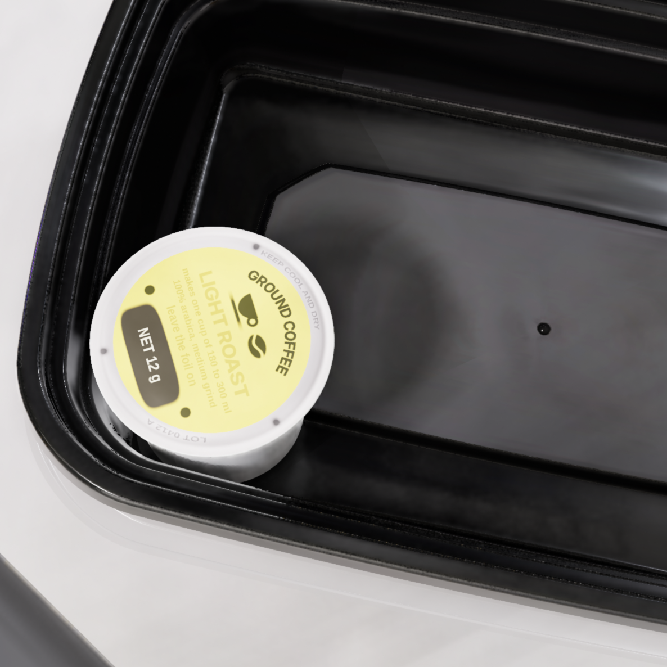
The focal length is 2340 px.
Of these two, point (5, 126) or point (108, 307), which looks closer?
point (108, 307)

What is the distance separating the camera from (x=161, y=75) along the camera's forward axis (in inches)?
20.87

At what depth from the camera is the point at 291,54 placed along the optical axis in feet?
1.825

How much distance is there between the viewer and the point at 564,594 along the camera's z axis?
473 mm

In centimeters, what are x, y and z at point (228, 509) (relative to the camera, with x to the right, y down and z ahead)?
(-2.1, 3.6, 47.6)

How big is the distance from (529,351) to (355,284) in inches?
1.68

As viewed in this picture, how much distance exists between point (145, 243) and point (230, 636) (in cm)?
9.0

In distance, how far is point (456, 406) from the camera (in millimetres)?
529

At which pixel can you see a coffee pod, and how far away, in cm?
(163, 352), 48.2 cm

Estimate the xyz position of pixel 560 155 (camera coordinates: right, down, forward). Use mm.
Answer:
(54, -42, 559)

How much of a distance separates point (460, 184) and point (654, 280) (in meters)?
0.051

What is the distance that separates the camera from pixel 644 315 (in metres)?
0.541

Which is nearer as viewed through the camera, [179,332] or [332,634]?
[179,332]

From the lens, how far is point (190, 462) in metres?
0.501

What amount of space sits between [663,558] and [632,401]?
3.7 cm

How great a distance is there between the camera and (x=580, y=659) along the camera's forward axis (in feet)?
1.703

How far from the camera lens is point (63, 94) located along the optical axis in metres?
0.566

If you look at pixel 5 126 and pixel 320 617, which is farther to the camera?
pixel 5 126
